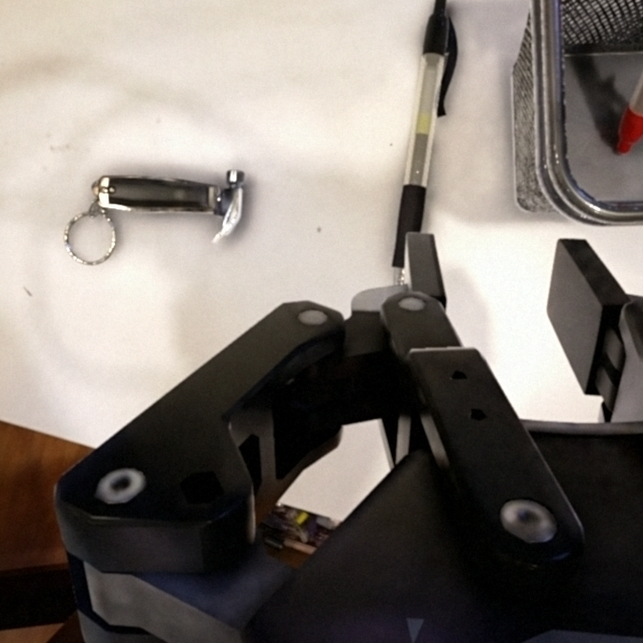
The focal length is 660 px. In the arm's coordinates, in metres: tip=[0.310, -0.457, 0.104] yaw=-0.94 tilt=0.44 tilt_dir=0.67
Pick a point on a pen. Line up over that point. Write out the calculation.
Pen: pixel (412, 196)
Going straight down, the gripper lands at: (440, 276)
Error right in the picture: about -0.015 m
Error up in the picture: about 0.035 m
Picture right, in the arm's axes = (cos(yaw), sin(yaw)) = (cos(-0.94), sin(-0.94)) = (0.590, -0.808)
Picture up, in the arm's axes = (-sin(yaw), cos(yaw)) = (0.808, 0.590)
Move = error right * picture right + error up * picture up = -0.015 * (0.590, -0.808) + 0.035 * (0.808, 0.590) = (0.019, 0.033) m
New position = tip + move = (0.310, -0.457) + (0.019, 0.033) = (0.329, -0.424) m
Distance to move = sqrt(0.019^2 + 0.033^2) = 0.038 m
Lined up before moving (within 0.02 m)? 0.038 >= 0.02, so no
